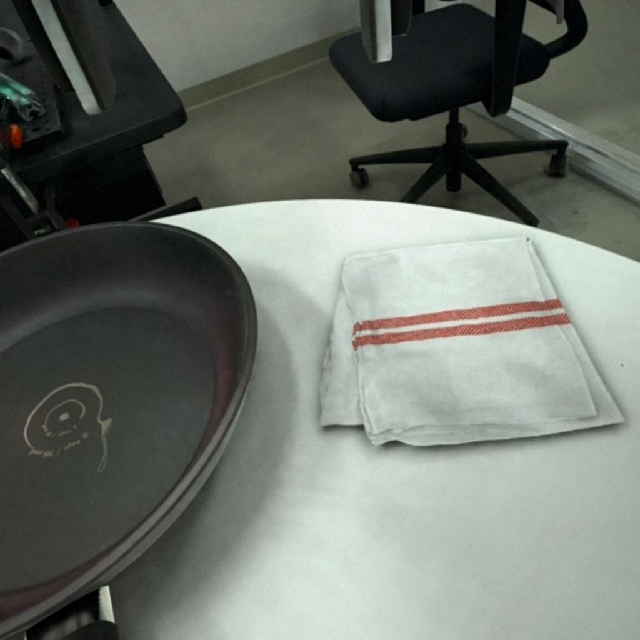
1. What's the distance to the office chair at (464, 68) from the camera position?
1) 119.2 centimeters
2) 79.4 centimeters
1
2. Can you tell how far the spot at pixel (37, 11) is from the camera?
1) 3.5 centimeters
2) 14.1 centimeters
3) 7.0 centimeters
4) 1.7 centimeters
2
3. Does the gap between the lens and the spot at pixel (592, 240) exceed 300 centimeters?
1) No
2) Yes
1
4. How long would a straight line from the office chair at (464, 68) to the spot at pixel (377, 284) be?
1) 29.8 centimeters
2) 101.8 centimeters
3) 55.1 centimeters
4) 188.0 centimeters
2
5. Checking: how far is the spot at pixel (152, 92) from my camera right now?
1) 258.5 centimeters
2) 62.5 centimeters
3) 30.7 centimeters
4) 127.1 centimeters
2
